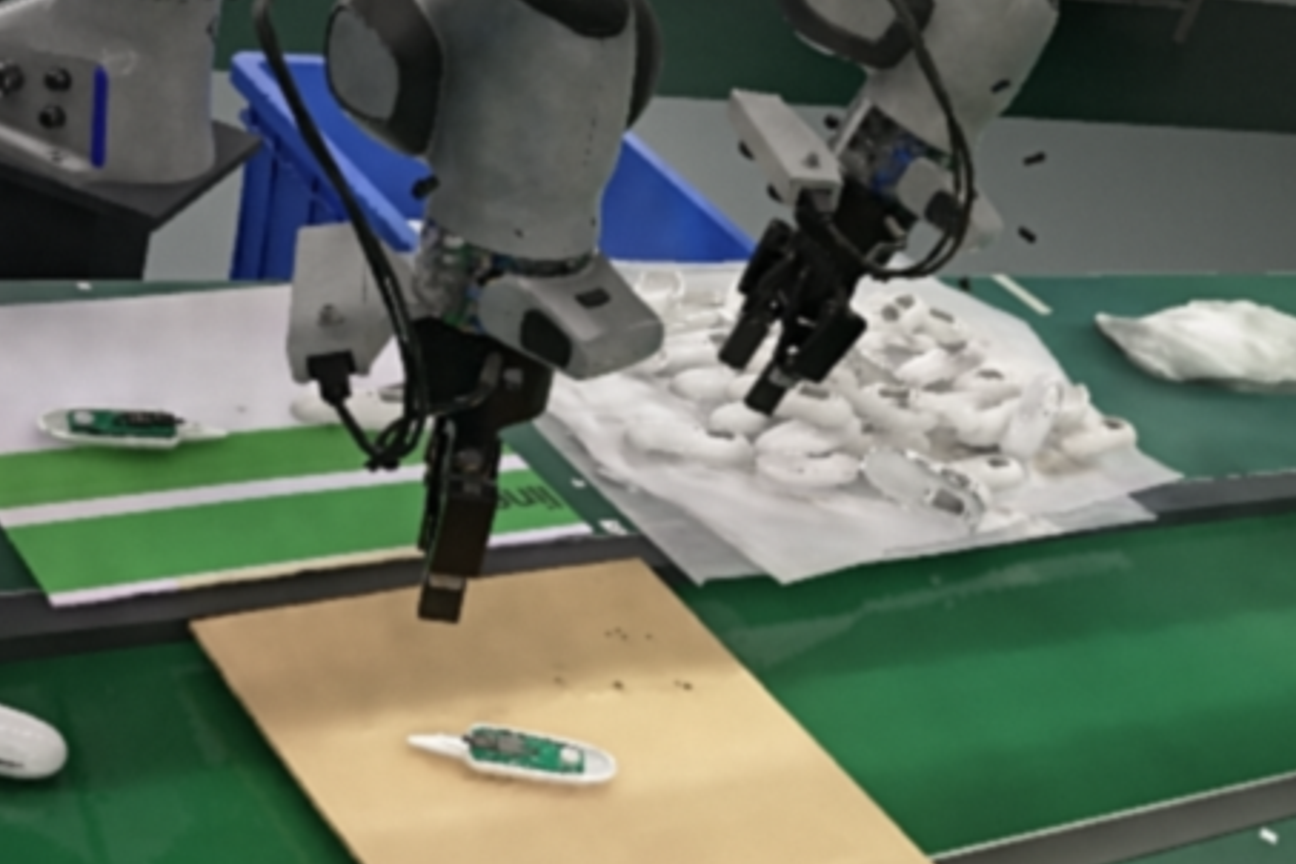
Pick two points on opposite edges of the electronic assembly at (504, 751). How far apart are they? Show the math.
Physical span ≈ 11.3 cm
Edge pixels: (409, 735), (615, 770)
Span in pixels = √((615 - 409)² + (770 - 735)²) = 209 px
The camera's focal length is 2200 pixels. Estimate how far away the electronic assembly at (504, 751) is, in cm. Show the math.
Distance = focal length × physical span / span in pixels = 2200 × 11.3 / 209 = 118.9 cm
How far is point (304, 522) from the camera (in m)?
1.341
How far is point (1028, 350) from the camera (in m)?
1.925
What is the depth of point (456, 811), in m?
1.157
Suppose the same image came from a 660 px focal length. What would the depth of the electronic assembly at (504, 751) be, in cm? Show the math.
Distance = focal length × physical span / span in pixels = 660 × 11.3 / 209 = 35.7 cm
